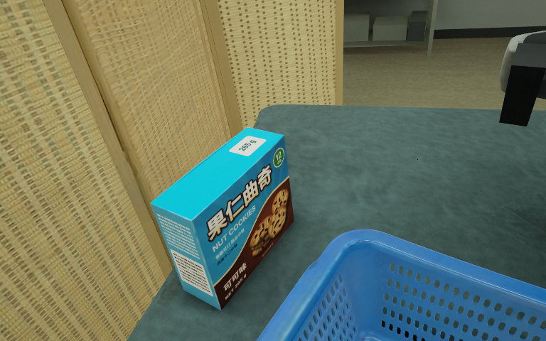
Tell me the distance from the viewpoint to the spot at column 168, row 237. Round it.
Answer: 39 cm
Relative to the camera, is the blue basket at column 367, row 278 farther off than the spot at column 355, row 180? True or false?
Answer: false
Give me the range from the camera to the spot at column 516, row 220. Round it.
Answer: 47 cm
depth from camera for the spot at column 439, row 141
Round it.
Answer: 64 cm
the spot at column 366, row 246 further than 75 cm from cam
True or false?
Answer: false
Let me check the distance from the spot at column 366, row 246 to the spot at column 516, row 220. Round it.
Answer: 27 cm
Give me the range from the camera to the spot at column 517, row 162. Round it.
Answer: 57 cm
